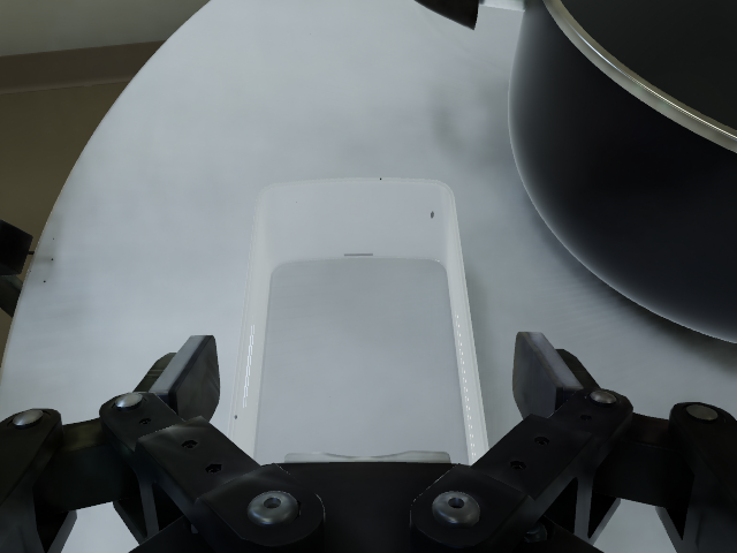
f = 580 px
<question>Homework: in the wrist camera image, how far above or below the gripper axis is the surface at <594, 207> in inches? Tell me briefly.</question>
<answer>I'd say 1.3 inches up.</answer>
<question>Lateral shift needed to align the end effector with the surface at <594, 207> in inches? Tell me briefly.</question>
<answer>Maybe 3.4 inches to the right.</answer>
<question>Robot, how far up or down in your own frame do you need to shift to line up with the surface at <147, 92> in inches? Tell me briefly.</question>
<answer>The surface at <147, 92> is 3.0 inches up.</answer>
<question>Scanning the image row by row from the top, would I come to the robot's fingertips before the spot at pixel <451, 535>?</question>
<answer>Yes.</answer>
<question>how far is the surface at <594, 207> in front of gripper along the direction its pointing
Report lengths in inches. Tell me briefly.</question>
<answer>Approx. 2.1 inches.</answer>
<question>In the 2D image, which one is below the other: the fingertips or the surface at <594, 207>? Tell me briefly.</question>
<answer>In the 2D image, the fingertips are below the surface at <594, 207>.</answer>
